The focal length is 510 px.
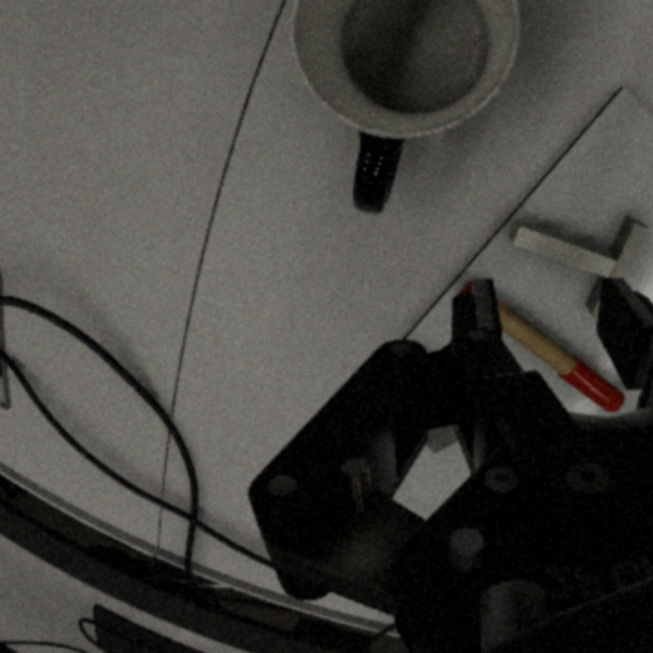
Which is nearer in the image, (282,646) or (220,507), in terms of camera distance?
(220,507)

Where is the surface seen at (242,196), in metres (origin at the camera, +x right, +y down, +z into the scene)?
(-0.051, -0.075, 0.292)

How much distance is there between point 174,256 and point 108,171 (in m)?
0.07

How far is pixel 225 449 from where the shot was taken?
0.39 metres

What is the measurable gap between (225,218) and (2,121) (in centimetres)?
19.7

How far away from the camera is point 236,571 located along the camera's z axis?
18.71 inches

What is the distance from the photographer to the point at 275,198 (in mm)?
289

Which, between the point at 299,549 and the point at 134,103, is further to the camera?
the point at 134,103

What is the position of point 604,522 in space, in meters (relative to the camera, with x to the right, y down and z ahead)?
(0.038, 0.029, 0.062)

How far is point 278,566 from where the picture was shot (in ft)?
0.28

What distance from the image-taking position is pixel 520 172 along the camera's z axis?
0.827 ft

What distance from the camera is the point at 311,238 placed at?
0.970 feet

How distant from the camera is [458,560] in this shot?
0.216 feet

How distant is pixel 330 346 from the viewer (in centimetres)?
32.7

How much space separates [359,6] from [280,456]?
228mm

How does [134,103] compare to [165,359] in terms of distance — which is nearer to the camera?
[134,103]

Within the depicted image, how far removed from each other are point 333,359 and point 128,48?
0.773 feet
